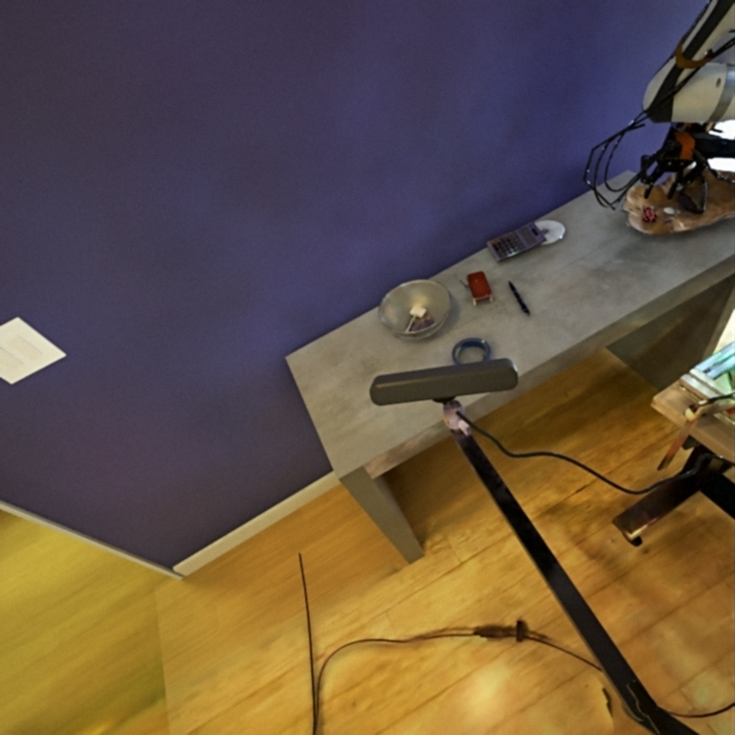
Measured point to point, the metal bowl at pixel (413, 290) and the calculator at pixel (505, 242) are 32 centimetres apart.
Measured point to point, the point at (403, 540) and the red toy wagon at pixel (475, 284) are 82 centimetres apart.
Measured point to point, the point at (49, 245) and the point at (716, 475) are 185 centimetres apart.
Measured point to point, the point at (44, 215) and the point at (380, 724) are 158 centimetres apart.
